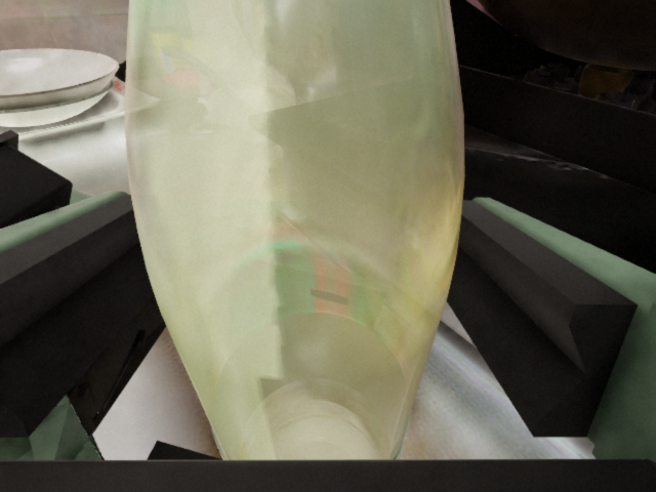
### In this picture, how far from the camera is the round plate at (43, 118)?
18.3 inches

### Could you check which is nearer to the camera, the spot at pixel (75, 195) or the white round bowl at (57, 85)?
the spot at pixel (75, 195)

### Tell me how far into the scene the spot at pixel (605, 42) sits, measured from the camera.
8.7 inches

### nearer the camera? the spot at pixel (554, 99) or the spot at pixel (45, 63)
the spot at pixel (554, 99)

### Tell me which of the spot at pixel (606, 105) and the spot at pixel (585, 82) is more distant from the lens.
the spot at pixel (585, 82)

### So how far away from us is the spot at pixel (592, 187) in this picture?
9.0 inches

